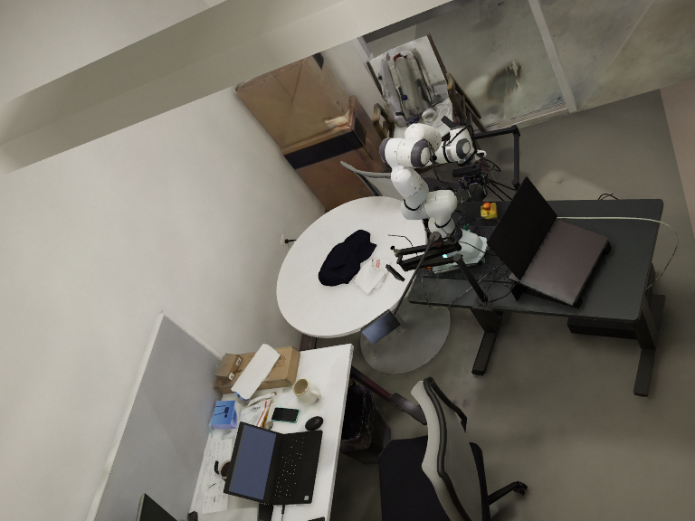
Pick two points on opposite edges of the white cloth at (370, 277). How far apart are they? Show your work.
Real size ≈ 20.3 cm
Opposite edges: (362, 290), (383, 259)
Size in the image = sqrt((383 - 362)^2 + (290 - 259)^2) = 37 px
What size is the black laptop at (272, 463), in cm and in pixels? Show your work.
Real size ≈ 38.2 cm
Opposite edges: (231, 457), (316, 470)
Size in the image = sqrt((316 - 231)^2 + (470 - 457)^2) = 86 px
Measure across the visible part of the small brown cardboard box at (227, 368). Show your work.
Real size ≈ 14.2 cm
Opposite edges: (222, 379), (234, 354)
Size in the image = sqrt((234 - 222)^2 + (379 - 354)^2) = 28 px
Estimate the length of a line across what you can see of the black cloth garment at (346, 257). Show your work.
Real size ≈ 37.2 cm
Opposite edges: (325, 285), (367, 231)
Size in the image = sqrt((367 - 325)^2 + (285 - 231)^2) = 68 px
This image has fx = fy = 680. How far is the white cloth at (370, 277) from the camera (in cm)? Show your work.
Distance = focal length * real size / size in the image = 680 * 20.3 / 37 = 373.1 cm
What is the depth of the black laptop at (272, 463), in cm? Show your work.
Distance = focal length * real size / size in the image = 680 * 38.2 / 86 = 302.0 cm
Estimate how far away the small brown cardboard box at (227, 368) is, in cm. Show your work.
Distance = focal length * real size / size in the image = 680 * 14.2 / 28 = 344.9 cm
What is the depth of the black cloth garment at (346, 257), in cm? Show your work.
Distance = focal length * real size / size in the image = 680 * 37.2 / 68 = 372.0 cm
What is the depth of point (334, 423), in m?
3.08
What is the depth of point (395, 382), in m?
3.96
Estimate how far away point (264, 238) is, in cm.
425.6
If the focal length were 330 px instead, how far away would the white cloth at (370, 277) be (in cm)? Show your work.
Distance = focal length * real size / size in the image = 330 * 20.3 / 37 = 181.1 cm
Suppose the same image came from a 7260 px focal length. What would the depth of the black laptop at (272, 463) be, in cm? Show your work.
Distance = focal length * real size / size in the image = 7260 * 38.2 / 86 = 3224.8 cm
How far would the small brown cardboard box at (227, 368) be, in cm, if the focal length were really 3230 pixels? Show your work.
Distance = focal length * real size / size in the image = 3230 * 14.2 / 28 = 1638.1 cm
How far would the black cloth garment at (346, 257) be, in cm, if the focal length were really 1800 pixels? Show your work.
Distance = focal length * real size / size in the image = 1800 * 37.2 / 68 = 984.7 cm
